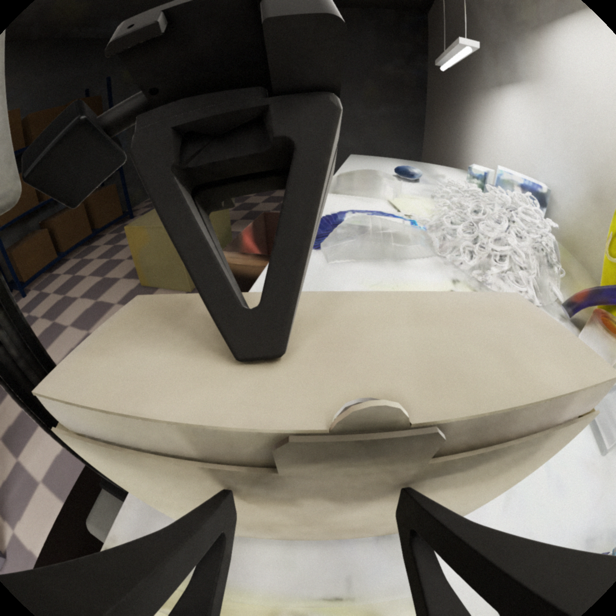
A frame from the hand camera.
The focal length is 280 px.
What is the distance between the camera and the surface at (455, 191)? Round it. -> 78 centimeters
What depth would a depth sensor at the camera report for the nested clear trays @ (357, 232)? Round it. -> 47 centimeters
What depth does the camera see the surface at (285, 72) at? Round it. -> 6 centimeters
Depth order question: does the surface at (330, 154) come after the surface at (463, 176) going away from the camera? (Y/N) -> N
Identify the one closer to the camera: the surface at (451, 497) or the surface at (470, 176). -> the surface at (451, 497)
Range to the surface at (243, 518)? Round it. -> 11 centimeters
